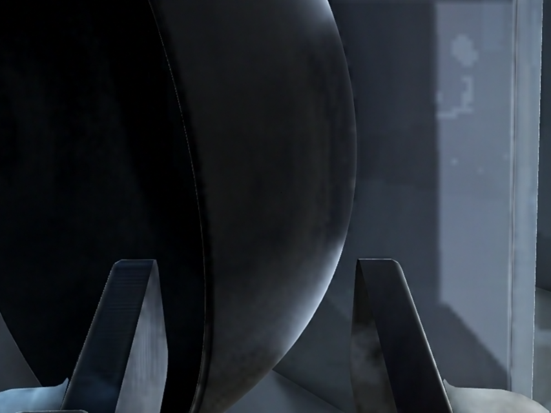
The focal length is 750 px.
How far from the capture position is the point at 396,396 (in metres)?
0.082

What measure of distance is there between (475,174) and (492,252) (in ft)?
0.058

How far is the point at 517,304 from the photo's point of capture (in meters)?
0.166

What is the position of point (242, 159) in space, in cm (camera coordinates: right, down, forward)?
(-0.6, -0.8, 13.0)

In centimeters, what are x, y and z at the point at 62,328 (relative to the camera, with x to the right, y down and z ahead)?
(-7.1, 4.0, 24.8)

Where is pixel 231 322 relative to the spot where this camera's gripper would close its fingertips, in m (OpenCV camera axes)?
(-0.005, 0.005, 0.021)

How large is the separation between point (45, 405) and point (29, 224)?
0.190 meters

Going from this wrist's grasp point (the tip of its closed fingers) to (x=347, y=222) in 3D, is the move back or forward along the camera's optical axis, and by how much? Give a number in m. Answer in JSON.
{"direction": "forward", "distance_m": 0.053}

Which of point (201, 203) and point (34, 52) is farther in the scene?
point (34, 52)

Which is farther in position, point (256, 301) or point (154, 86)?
point (154, 86)

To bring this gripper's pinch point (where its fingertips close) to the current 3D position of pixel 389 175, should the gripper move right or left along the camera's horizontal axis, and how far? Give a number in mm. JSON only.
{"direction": "right", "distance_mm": 31}

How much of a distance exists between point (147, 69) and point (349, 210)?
0.380ft

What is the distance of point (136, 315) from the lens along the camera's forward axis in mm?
97

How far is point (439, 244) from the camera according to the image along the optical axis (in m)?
0.177

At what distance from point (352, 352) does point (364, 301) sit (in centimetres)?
1.6

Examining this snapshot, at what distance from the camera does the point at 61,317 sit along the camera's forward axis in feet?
0.824

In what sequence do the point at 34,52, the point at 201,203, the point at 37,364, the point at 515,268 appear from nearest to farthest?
the point at 201,203, the point at 515,268, the point at 37,364, the point at 34,52

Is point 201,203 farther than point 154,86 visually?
No

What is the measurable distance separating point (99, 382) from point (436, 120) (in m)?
0.107

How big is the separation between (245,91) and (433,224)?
6.7cm

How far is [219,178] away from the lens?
0.414 feet

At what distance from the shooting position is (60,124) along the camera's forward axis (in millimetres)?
270

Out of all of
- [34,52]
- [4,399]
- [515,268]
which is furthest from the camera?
[34,52]

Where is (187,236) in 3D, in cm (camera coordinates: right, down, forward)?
(-3.0, 1.0, 25.8)

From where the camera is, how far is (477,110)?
15.8cm

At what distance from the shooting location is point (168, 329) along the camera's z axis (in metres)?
0.243

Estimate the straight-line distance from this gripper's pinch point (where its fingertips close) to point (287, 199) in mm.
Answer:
30
